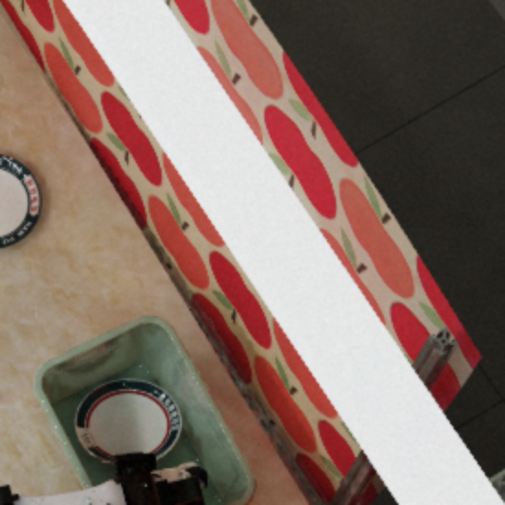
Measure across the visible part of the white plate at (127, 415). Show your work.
True size ≈ 17.7 cm
Edge pixels: (75, 426), (179, 414)
Size in pixels = √((179 − 75)² + (426 − 414)²) = 105 px
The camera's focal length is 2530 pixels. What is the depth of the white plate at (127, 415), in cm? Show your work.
Depth = focal length × true size ÷ size in pixels = 2530 × 17.7 ÷ 105 = 426.5 cm
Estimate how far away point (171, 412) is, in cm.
426.0
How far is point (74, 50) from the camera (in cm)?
433.0
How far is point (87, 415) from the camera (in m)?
4.267
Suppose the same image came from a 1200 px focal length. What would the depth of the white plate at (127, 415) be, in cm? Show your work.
Depth = focal length × true size ÷ size in pixels = 1200 × 17.7 ÷ 105 = 202.3 cm
